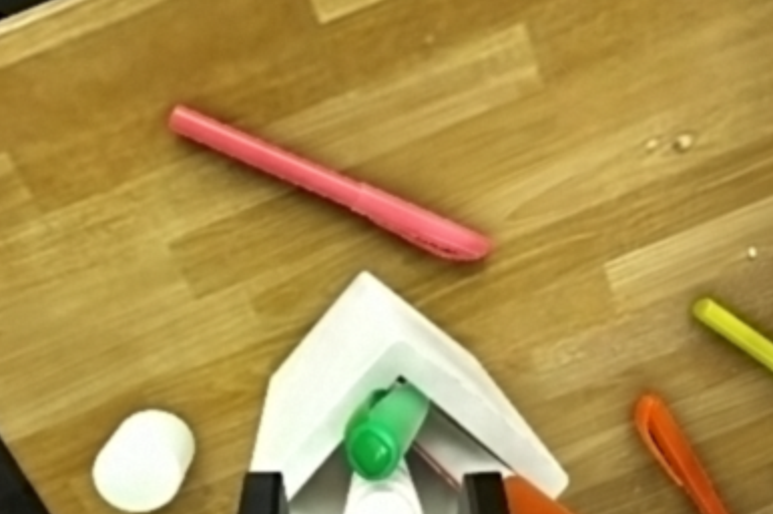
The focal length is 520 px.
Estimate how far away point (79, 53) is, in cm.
19.6
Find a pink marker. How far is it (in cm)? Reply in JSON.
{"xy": [310, 179], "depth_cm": 20.4}
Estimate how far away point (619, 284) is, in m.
0.239
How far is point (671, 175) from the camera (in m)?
0.230
